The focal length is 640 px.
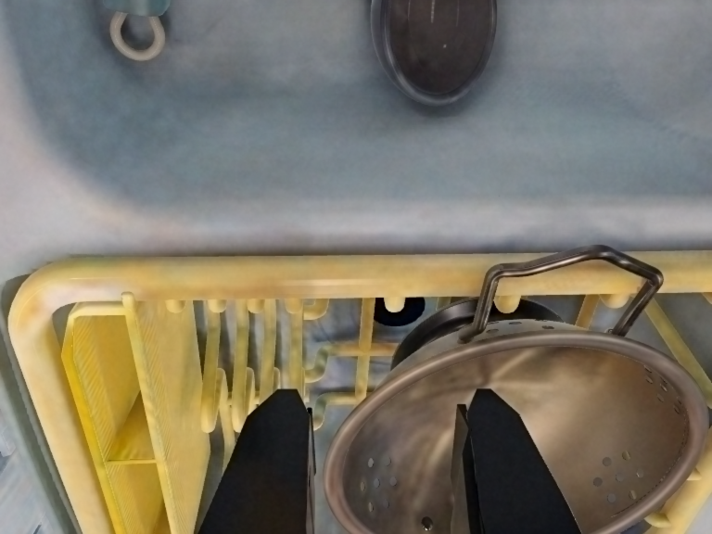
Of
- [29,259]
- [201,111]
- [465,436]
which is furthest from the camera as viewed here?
[201,111]

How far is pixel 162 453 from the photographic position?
16.4cm

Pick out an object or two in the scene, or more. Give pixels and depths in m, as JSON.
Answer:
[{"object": "yellow dish rack", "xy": [88, 405], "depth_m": 0.151}, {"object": "spatula", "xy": [137, 8], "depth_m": 0.143}]

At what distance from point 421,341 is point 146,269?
88mm

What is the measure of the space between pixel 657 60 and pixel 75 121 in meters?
0.150

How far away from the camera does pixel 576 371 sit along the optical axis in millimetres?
186

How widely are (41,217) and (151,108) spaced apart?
45mm

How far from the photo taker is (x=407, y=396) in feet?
0.618

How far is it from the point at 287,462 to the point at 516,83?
0.120 meters

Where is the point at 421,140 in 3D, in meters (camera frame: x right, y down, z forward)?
(0.016, -0.031, 0.157)

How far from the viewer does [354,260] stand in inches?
5.29

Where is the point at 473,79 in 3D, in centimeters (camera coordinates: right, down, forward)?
(2.9, -4.7, 15.9)

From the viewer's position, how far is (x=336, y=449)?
0.157 metres

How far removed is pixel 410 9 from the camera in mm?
162

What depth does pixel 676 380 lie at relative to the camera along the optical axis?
0.492ft

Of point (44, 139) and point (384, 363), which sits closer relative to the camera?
point (44, 139)

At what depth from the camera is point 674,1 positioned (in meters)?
0.170

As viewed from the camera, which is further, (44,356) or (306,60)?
(306,60)
